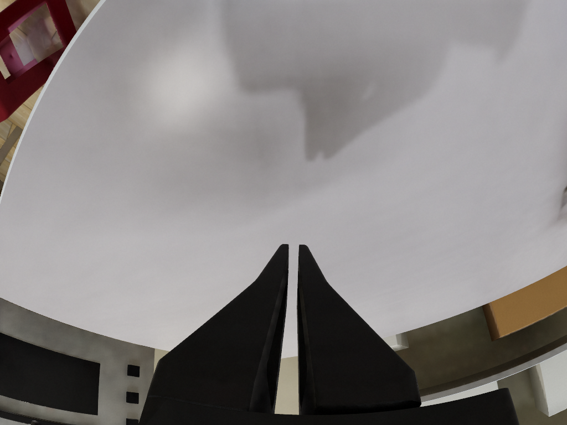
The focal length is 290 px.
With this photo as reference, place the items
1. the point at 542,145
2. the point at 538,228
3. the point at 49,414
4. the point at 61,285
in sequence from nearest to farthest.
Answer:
the point at 542,145 → the point at 538,228 → the point at 61,285 → the point at 49,414

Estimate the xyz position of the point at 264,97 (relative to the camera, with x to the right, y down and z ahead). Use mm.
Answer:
(-7, -43, 101)

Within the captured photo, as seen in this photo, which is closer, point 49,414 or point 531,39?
point 531,39

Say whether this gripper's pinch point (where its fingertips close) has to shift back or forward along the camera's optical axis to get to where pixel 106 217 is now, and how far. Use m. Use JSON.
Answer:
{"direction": "forward", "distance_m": 0.033}

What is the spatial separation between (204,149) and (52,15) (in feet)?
2.789

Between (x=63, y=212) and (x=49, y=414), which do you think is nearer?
(x=63, y=212)

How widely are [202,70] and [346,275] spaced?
0.683ft

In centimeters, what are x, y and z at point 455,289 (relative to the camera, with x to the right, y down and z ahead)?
(24.3, 10.9, 34.4)

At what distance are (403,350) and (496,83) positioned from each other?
149.7 centimetres

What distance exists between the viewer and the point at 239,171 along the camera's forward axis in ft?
0.435

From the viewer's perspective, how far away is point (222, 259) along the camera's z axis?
20.4 cm

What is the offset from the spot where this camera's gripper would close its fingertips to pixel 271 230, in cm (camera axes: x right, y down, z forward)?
(-1.2, -0.7, 5.8)

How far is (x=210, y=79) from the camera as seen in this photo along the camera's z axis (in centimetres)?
9.3

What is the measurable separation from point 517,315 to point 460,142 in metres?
1.053

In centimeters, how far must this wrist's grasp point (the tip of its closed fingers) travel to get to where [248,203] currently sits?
4.7

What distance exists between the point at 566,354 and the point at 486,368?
0.449m

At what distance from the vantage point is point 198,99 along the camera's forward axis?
0.099 metres

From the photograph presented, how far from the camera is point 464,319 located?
3.808ft

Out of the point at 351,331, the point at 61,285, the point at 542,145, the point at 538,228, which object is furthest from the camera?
the point at 61,285

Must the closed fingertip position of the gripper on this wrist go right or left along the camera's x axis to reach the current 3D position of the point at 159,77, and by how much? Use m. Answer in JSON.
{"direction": "left", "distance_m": 0.049}

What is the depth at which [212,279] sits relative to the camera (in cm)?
23.2

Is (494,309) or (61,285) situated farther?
(494,309)

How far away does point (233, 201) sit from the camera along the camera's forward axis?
150 millimetres

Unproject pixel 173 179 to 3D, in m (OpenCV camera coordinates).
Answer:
(-0.054, -0.016, 0.132)

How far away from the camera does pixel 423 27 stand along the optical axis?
0.255 feet

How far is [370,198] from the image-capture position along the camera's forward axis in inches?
6.18

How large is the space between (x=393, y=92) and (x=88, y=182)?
0.497 ft
